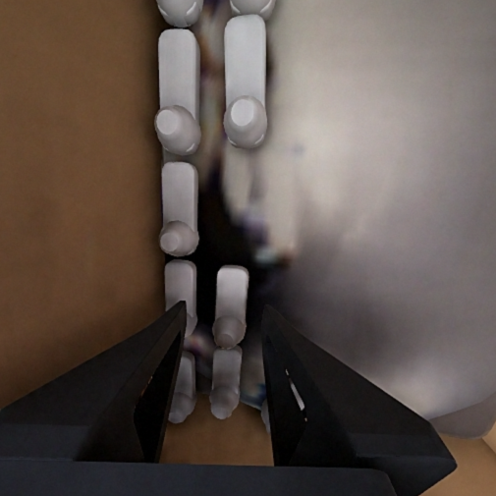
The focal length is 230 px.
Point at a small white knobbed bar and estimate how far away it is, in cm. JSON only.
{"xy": [231, 327], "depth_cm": 12.4}
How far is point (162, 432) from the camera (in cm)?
8.7
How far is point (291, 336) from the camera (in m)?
0.08
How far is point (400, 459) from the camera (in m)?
0.04
